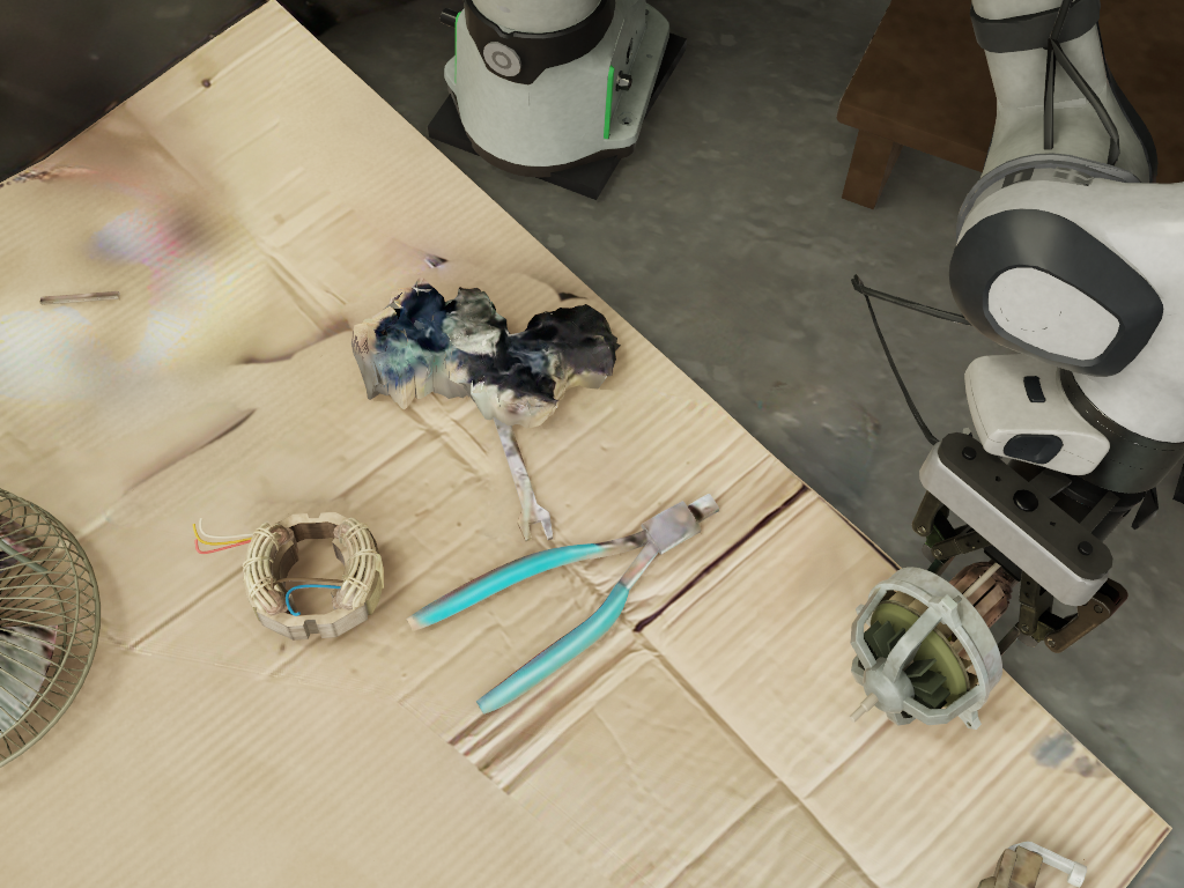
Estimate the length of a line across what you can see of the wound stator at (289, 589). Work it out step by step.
Actual span: about 8.8 cm
Opposite edges: (286, 518), (292, 639)
Apparent span = sqrt((292 - 286)^2 + (639 - 518)^2) = 121 px
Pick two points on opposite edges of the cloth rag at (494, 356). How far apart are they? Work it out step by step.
Actual span: about 20.5 cm
Opposite edges: (352, 333), (612, 375)
Apparent span = sqrt((612 - 352)^2 + (375 - 333)^2) = 263 px
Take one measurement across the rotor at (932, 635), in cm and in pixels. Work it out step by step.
Actual span: about 9.9 cm
Opposite edges: (929, 724), (935, 574)
Apparent span = sqrt((935 - 929)^2 + (724 - 574)^2) = 150 px
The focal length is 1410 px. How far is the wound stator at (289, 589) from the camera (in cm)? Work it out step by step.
Distance from the camera = focal length * actual span / apparent span = 1410 * 8.8 / 121 = 102.5 cm
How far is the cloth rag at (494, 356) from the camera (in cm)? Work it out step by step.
Distance from the camera = focal length * actual span / apparent span = 1410 * 20.5 / 263 = 109.9 cm
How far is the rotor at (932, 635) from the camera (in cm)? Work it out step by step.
Distance from the camera = focal length * actual span / apparent span = 1410 * 9.9 / 150 = 93.1 cm
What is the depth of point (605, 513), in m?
1.08
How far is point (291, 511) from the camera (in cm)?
107.8
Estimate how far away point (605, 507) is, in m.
1.08
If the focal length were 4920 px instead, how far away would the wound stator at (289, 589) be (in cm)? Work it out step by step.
Distance from the camera = focal length * actual span / apparent span = 4920 * 8.8 / 121 = 357.8 cm
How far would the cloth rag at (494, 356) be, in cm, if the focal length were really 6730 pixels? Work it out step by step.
Distance from the camera = focal length * actual span / apparent span = 6730 * 20.5 / 263 = 524.6 cm
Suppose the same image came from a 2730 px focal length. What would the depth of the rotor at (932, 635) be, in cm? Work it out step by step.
Distance from the camera = focal length * actual span / apparent span = 2730 * 9.9 / 150 = 180.2 cm
